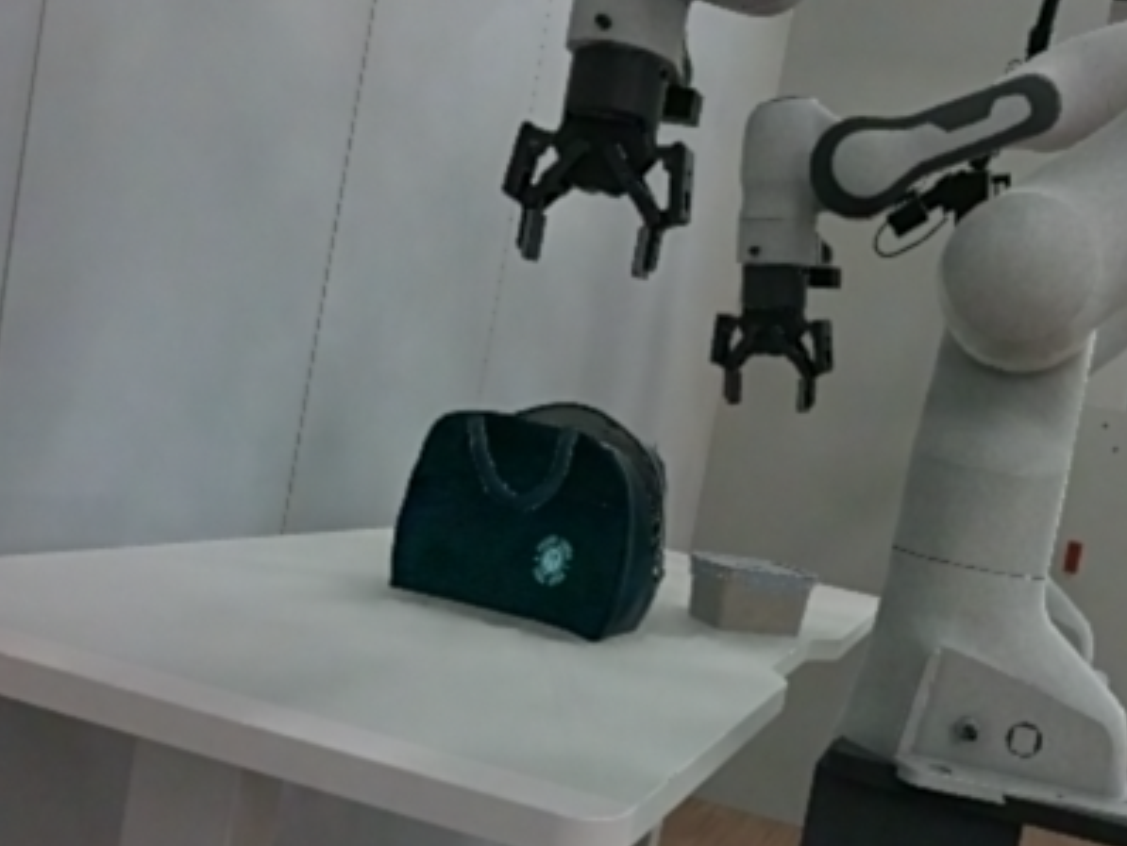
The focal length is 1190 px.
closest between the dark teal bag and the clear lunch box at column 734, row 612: dark teal bag
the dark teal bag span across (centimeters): 24.5
